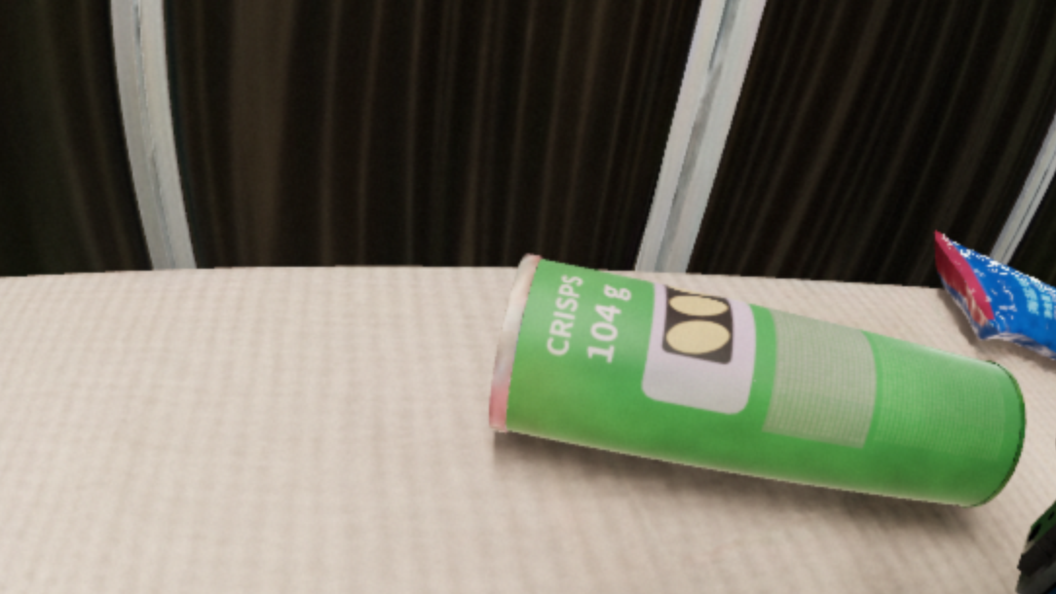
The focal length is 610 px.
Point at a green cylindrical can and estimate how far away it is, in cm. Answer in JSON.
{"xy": [587, 343], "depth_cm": 19.5}
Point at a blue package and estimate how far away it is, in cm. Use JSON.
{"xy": [1018, 304], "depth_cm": 34.8}
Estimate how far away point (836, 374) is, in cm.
20.0
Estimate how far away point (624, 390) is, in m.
0.196
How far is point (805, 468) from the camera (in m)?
0.207
